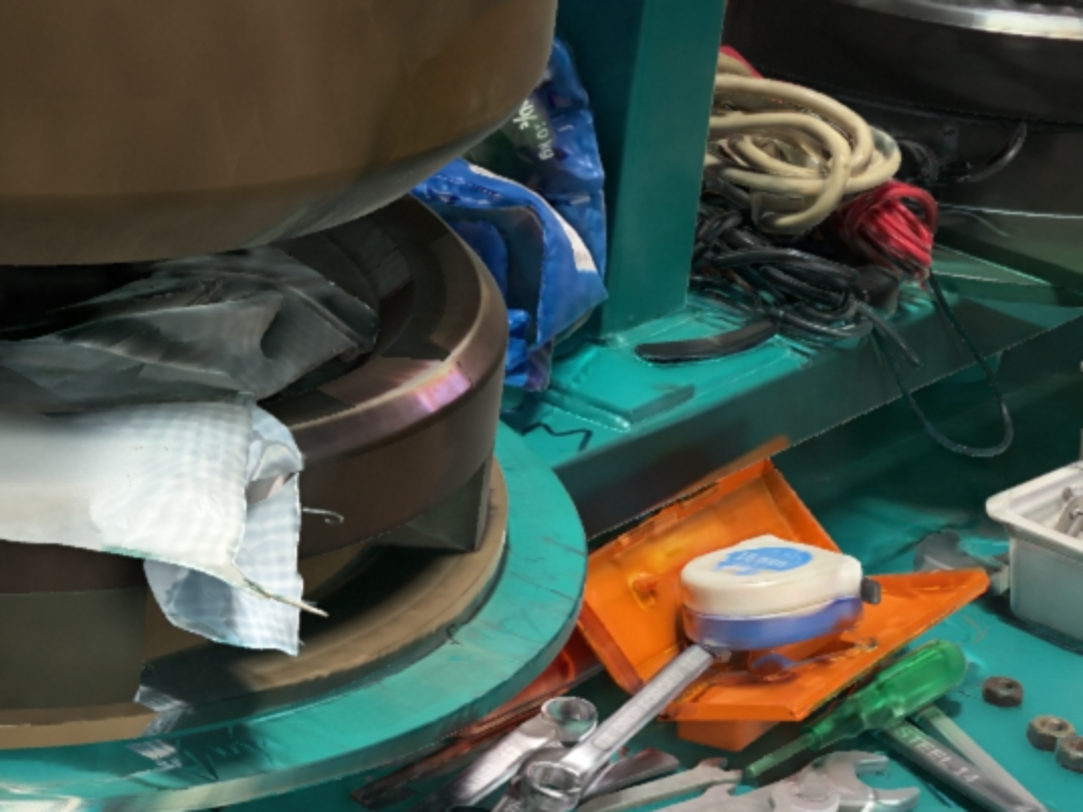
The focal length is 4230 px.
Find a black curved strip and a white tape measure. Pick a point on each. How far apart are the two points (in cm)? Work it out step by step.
Black curved strip: pixel (748, 338), depth ~ 171.2 cm
White tape measure: pixel (770, 592), depth ~ 165.0 cm
Offset in the image plane ~ 10.3 cm
Depth offset = 171.2 - 165.0 = 6.2 cm
Total distance = sqrt(offset in the image plane**2 + depth offset**2) = sqrt(10.3**2 + 6.2**2) = 12.0 cm
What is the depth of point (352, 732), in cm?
135.7
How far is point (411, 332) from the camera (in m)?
1.430
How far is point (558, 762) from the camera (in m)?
1.580
